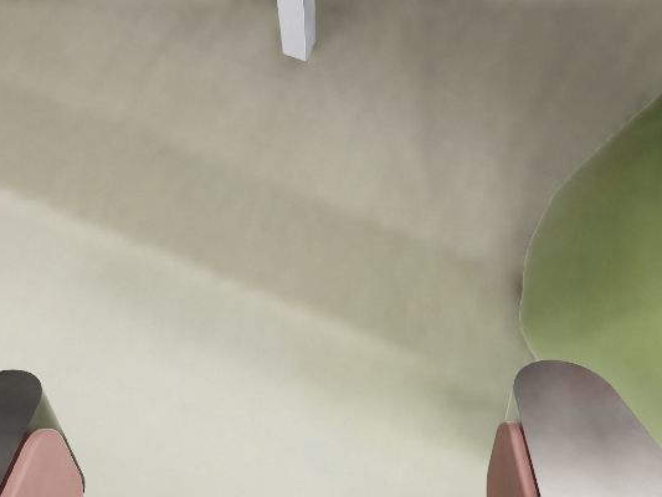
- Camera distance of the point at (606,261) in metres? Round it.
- ~0.46 meters
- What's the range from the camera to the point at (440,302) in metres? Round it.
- ~0.76 meters
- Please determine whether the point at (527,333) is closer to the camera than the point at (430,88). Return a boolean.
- true
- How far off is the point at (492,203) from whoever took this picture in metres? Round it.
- ~0.79 meters
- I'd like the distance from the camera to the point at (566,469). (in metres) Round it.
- ~0.09 meters
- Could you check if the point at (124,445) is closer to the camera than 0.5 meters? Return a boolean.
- false
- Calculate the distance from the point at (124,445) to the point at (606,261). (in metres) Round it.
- ~0.62 meters
